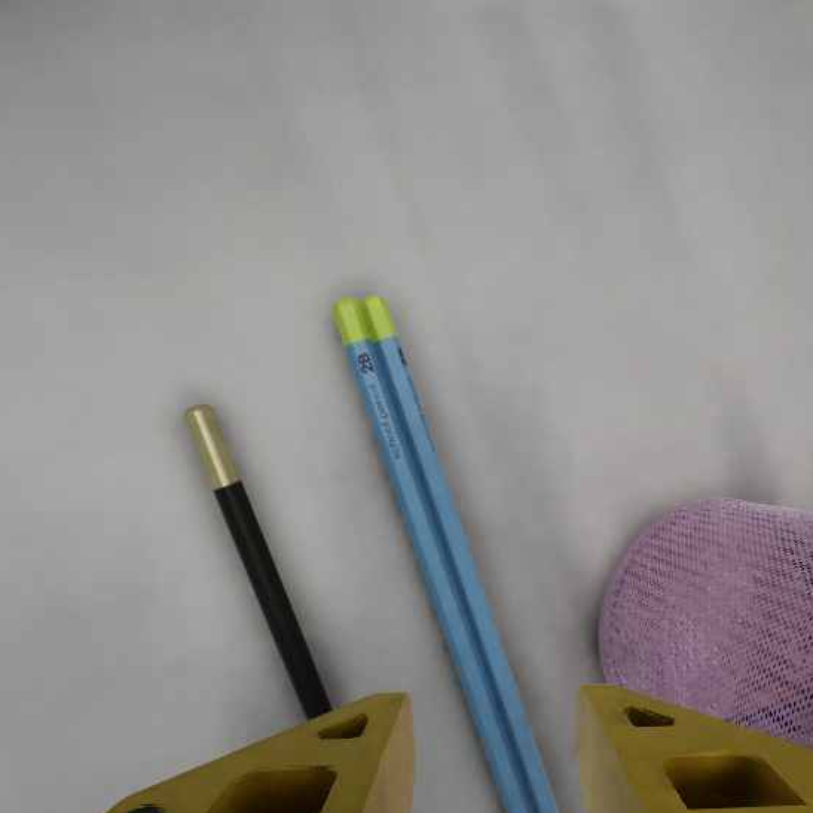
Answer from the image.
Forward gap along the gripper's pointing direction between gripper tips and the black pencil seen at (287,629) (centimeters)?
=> Around 6 centimeters forward.
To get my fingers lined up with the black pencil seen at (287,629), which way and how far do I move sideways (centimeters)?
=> About 5 centimeters to the left.
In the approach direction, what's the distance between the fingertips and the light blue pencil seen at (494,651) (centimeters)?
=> 7 centimeters in the pointing direction.
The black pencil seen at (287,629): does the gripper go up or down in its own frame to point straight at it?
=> To aim directly at the black pencil seen at (287,629), the end effector must shift, in its own frame, down.
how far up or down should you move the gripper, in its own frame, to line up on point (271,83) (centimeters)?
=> For the arm to point straight at point (271,83), its up/down shift in the gripper's frame is 10 centimeters up.
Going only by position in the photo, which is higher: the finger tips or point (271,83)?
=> In the photo, point (271,83) appears higher than the finger tips.
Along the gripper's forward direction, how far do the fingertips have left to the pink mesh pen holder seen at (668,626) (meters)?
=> Approximately 0.06 meters.
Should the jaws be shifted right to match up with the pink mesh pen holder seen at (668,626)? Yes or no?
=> yes
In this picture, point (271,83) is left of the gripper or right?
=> It's left for point (271,83).
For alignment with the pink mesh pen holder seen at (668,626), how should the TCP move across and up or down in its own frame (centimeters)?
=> The gripper should go 4 centimeters to the right and 3 centimeters down.
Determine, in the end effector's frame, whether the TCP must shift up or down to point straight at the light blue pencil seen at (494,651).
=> In the gripper's own frame, the vertical direction toward the light blue pencil seen at (494,651) is down.
